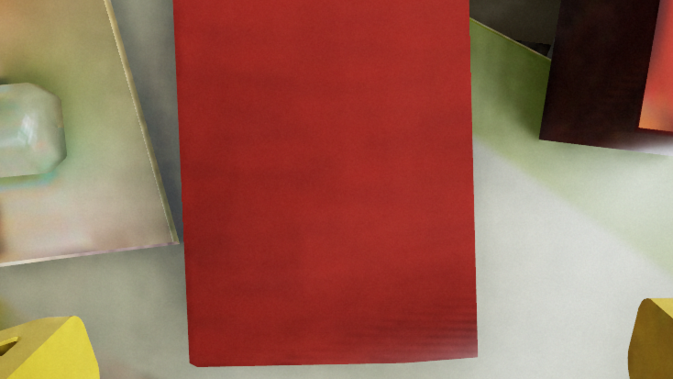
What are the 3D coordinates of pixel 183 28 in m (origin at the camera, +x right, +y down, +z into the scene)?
(-0.027, -0.028, 0.119)

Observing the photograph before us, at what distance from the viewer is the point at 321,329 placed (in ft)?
0.397

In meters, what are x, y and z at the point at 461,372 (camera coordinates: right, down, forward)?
(0.028, 0.041, 0.150)

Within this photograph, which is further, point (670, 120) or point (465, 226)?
point (465, 226)

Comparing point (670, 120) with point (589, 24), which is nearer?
point (670, 120)

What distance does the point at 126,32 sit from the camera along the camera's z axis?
14.9 cm

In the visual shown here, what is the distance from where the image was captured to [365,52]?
118 millimetres

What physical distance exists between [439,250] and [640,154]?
0.058 m

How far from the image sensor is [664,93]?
0.311ft

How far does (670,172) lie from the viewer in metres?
0.147

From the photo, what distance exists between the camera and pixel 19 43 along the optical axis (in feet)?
0.470

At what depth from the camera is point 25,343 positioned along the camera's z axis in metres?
0.085

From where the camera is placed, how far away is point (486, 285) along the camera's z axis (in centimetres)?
14.9

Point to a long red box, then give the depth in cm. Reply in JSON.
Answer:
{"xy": [367, 114], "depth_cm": 11.9}

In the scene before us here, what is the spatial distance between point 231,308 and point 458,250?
4.2cm

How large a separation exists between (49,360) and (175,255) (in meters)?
0.065

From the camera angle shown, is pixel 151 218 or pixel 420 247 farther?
pixel 151 218

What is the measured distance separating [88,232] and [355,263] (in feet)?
0.202
